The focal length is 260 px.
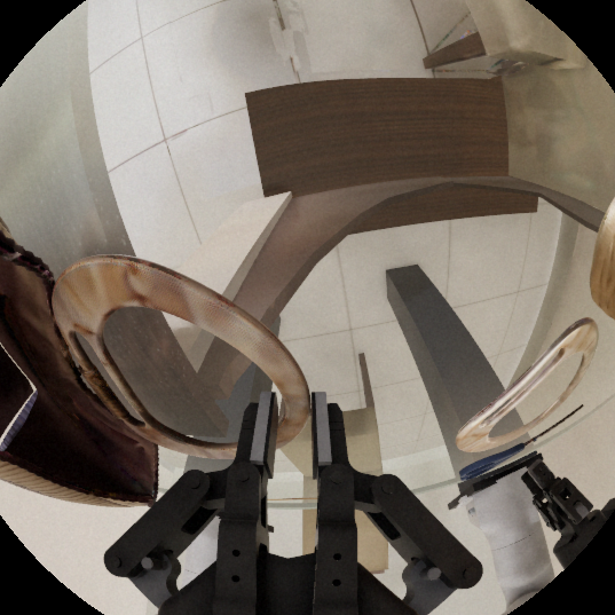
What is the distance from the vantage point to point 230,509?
0.066m

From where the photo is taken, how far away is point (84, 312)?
0.086 m

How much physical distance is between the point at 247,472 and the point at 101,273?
0.093m

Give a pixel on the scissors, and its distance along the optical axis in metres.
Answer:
[489,460], 0.226 metres

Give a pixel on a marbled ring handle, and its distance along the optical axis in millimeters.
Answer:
[588,343], 116 millimeters

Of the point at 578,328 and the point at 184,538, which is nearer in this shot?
the point at 184,538

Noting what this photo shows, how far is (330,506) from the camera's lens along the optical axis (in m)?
0.068

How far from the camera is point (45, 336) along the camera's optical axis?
0.095 meters

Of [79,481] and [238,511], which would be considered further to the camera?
[79,481]

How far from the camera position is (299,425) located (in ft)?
0.419

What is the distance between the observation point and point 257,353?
0.097 meters

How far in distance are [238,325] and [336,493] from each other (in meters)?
0.069

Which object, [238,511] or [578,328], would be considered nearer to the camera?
[238,511]

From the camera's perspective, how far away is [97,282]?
78 millimetres

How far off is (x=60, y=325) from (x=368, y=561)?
4.544 ft

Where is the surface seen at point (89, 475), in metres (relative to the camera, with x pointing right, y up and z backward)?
(-0.211, -0.167, -0.147)

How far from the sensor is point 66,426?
0.503ft

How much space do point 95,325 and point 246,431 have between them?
0.085 m

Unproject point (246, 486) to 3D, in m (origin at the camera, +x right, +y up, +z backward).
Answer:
(-0.021, -0.063, -0.074)
